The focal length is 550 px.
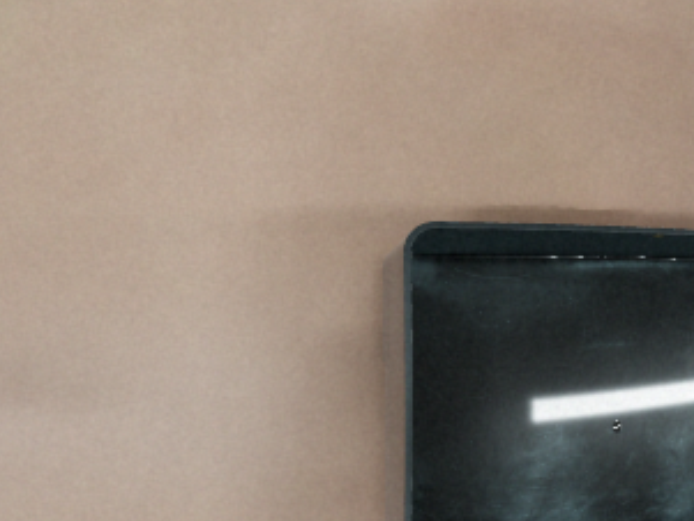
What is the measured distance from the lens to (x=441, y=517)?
313 mm

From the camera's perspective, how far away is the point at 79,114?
32.3 centimetres

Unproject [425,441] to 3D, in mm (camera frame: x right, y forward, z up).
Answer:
(47, 317, -108)

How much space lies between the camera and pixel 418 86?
0.338 metres

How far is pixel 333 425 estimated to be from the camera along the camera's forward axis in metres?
0.318

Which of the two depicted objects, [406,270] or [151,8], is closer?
[406,270]

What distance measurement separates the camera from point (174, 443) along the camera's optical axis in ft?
1.021

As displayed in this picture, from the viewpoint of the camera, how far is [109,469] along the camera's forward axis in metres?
0.307

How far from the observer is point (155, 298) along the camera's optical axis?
12.50 inches

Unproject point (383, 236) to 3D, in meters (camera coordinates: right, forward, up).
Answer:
(0.022, 0.329, 0.014)

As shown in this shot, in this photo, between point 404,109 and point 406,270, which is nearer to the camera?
point 406,270

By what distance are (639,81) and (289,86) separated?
0.816ft

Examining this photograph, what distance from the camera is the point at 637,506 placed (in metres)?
0.321

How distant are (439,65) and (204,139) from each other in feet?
0.511

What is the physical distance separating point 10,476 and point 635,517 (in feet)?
1.402

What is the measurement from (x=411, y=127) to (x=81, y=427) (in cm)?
27.8

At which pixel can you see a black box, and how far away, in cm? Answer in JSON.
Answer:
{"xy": [609, 450], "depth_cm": 32.3}

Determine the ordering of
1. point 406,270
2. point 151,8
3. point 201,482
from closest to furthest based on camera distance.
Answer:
point 406,270 → point 201,482 → point 151,8
